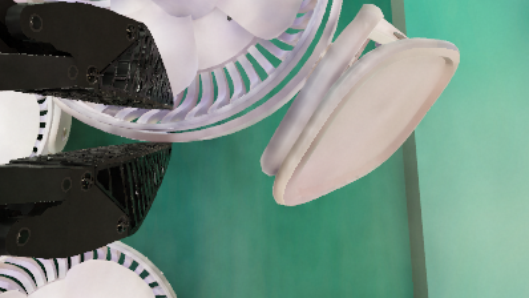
how do i move the hand so it points straight at the point at [88, 280], left/right and up/down
8.6 cm left and 9.7 cm down.
If the gripper moves 9.8 cm in the direction it points, is it still short of the point at [239, 190], or not? Return a boolean.
true
What's the remaining forward stroke to the point at [88, 280]?
8.0 cm in the pointing direction.
Report the point at [239, 190]'s offset above or below the gripper's aim line in the gripper's frame.
5.1 cm down relative to the gripper axis.
